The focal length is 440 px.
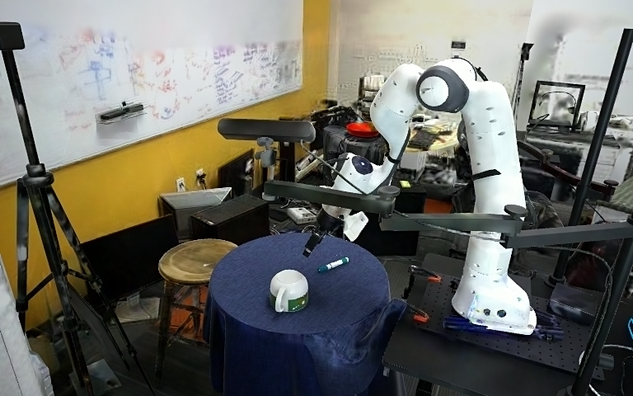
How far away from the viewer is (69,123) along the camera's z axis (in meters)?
2.104

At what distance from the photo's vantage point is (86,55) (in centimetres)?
211.9

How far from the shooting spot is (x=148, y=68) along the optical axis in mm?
2488

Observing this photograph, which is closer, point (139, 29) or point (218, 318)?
point (218, 318)

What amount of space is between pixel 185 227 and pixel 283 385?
1.699 metres

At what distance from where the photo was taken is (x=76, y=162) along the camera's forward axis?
7.176 ft

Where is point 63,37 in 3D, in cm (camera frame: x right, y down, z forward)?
(-114.4, -72.6, 199.5)

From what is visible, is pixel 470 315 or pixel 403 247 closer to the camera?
pixel 470 315

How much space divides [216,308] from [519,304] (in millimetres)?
874

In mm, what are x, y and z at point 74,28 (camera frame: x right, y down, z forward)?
(-1117, -782, 2034)

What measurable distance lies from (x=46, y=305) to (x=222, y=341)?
130.6 centimetres

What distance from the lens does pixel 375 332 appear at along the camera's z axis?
124.5 centimetres

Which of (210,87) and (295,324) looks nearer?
(295,324)

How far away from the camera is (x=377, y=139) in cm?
309.8

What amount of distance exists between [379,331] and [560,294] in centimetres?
54.9

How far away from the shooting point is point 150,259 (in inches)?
93.63

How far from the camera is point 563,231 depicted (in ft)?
2.539

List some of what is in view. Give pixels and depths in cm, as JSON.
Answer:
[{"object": "mini desktop computer", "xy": [580, 306], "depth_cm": 124.6}, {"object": "white green cup", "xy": [291, 280], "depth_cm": 132.9}, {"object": "stool", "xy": [197, 266], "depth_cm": 180.9}]
